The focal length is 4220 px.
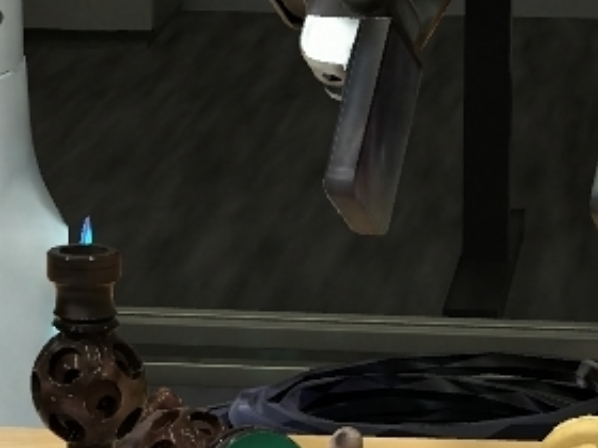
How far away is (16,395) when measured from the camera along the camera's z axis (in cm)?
135.0

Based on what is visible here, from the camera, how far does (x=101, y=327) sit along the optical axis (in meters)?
0.92

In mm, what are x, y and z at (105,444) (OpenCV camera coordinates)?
(-43, 49, 932)

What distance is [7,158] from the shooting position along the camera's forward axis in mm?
1349

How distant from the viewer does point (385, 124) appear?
31.49 inches

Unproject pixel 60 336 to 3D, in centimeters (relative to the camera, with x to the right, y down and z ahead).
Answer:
(-5.2, 2.5, 93.0)

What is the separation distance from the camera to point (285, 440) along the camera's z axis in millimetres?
1040

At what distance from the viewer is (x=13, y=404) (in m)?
1.35

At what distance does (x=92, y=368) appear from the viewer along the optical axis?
921 millimetres

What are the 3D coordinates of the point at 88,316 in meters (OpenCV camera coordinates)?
(-0.046, 0.020, 0.922)

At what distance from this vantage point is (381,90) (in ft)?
2.61

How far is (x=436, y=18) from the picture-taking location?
2.693 feet
